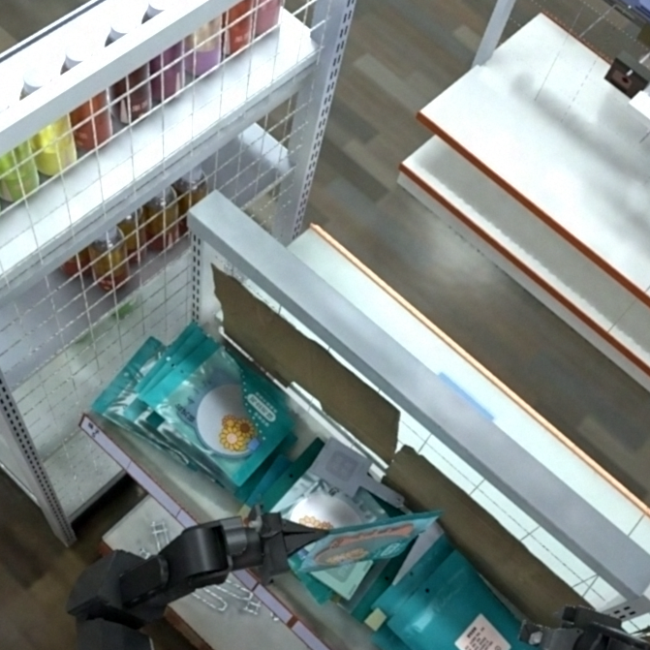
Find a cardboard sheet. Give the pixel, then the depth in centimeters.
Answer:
[382, 434], 149.4 centimeters

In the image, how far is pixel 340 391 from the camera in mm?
1495

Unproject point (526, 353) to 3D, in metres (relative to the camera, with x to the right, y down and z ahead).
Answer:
(0.671, 0.095, 2.897)

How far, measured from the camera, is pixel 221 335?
5.687ft

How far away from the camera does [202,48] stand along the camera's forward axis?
140.0 centimetres

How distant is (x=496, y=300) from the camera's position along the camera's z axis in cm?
297.8

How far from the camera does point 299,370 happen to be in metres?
1.57

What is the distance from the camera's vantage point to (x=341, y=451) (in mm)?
1589

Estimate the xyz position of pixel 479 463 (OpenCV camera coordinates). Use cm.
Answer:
(23.0, 20.6, 128.0)

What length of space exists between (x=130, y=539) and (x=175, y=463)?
816 millimetres

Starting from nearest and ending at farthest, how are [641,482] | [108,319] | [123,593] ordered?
[123,593]
[108,319]
[641,482]

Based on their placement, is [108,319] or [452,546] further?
[108,319]

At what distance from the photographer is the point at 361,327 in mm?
1363

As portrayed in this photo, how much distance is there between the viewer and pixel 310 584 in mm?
1460

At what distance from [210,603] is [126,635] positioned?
43.82 inches

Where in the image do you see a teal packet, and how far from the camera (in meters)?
(391, 531), 1.265 meters

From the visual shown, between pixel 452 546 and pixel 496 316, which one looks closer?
pixel 452 546

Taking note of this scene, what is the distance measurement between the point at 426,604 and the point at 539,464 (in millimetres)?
365

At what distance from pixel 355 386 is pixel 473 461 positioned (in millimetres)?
241
